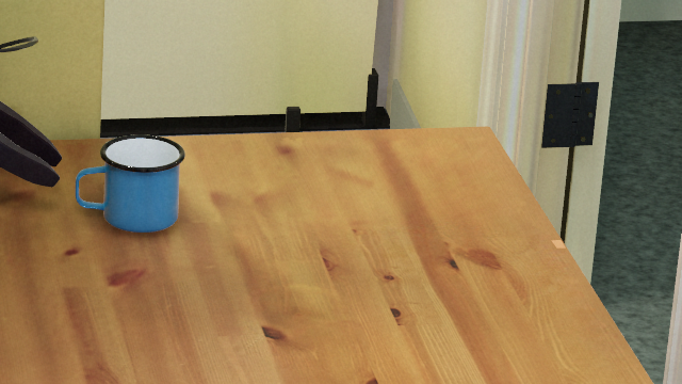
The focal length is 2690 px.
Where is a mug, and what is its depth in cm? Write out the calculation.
Pixel: (141, 189)
Edges: (76, 175), (178, 188)
Apparent span = √((178 - 76)² + (188 - 175)²) = 103 px
Actual span ≈ 11.0 cm
Depth = focal length · actual span / apparent span = 2690 · 11.0 / 103 = 287.3 cm
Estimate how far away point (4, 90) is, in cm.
309.2
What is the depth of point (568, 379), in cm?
265.0
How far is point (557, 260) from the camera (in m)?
2.889
